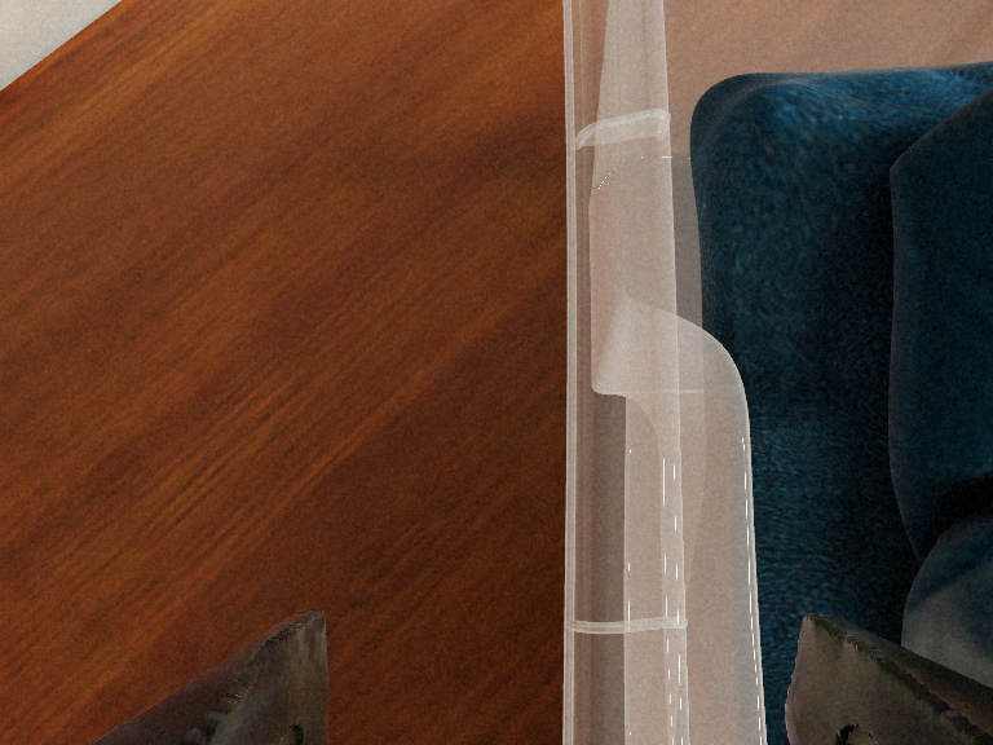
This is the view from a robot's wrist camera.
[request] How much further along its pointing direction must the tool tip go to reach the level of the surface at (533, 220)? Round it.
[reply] Along where the gripper points, the separation between its tips and the surface at (533, 220) is 15 cm.
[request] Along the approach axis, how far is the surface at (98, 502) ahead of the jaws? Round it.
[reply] Only counting the approach direction, the surface at (98, 502) is forward of the fingertip plane by 11 cm.
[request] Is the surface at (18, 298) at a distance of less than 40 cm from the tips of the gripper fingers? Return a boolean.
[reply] True
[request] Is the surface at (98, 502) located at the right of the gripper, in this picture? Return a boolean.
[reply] False
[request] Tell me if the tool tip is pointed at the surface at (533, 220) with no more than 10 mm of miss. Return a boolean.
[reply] False
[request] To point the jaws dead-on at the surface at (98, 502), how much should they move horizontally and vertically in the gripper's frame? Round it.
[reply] To line the gripper up with the surface at (98, 502) in its own frame, it should move 11 cm left and 4 cm down.
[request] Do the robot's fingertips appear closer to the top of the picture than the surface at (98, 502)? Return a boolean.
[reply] False.
